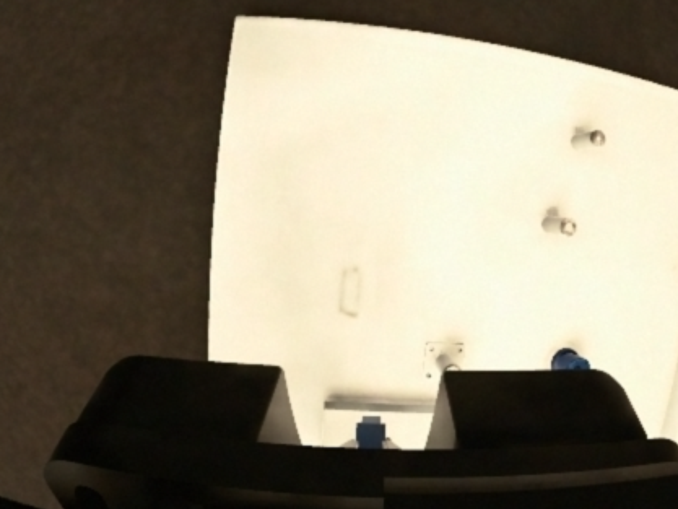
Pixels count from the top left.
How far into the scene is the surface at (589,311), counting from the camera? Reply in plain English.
It's roughly 212 mm from the lens.
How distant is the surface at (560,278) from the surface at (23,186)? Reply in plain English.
I get 250 mm.
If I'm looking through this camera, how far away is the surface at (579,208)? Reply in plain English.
Roughly 206 mm.
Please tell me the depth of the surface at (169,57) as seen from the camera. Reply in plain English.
Roughly 201 mm.
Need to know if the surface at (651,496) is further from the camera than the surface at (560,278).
no
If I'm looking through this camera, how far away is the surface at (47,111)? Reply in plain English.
201 mm.
